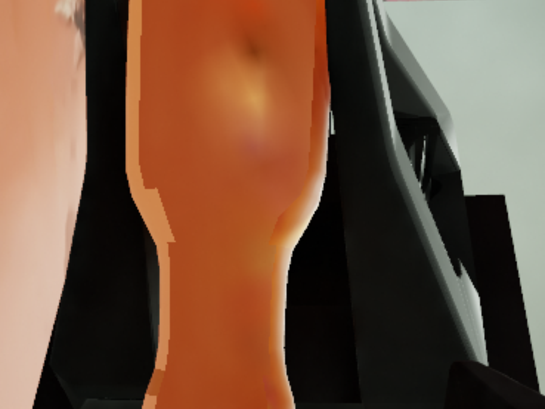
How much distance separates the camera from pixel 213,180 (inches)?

about 4.0 in

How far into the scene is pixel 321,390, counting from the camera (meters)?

about 0.143 m

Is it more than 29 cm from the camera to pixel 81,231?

no

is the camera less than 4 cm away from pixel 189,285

no

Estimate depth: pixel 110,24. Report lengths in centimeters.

about 11.2 cm

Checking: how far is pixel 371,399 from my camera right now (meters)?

about 0.135 m

